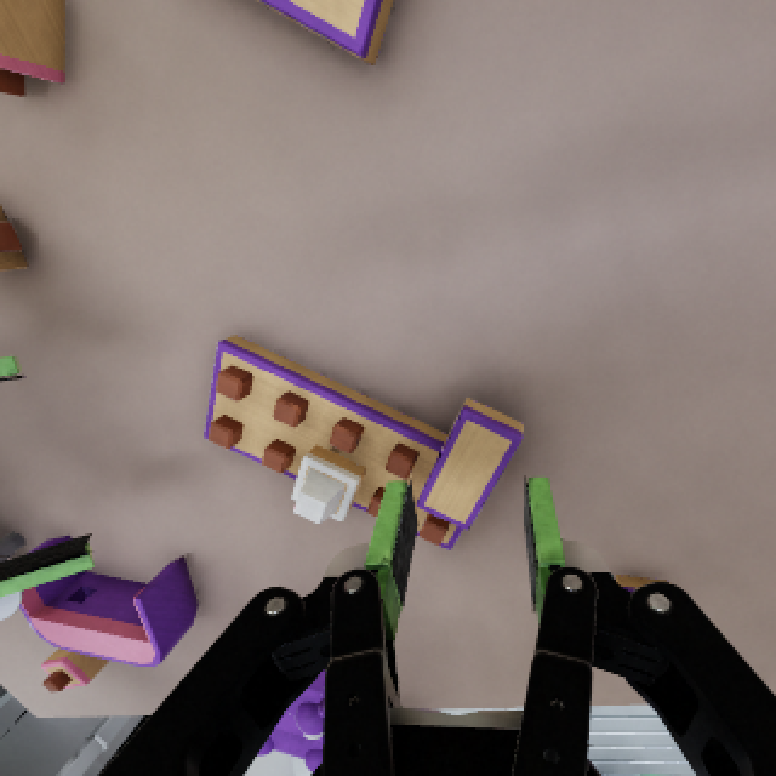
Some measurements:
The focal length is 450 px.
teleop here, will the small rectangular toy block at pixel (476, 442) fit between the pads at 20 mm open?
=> no
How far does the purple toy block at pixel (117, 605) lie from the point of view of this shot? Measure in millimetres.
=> 341 mm
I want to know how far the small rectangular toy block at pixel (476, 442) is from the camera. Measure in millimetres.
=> 214 mm
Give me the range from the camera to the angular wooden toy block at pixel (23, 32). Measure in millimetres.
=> 179 mm
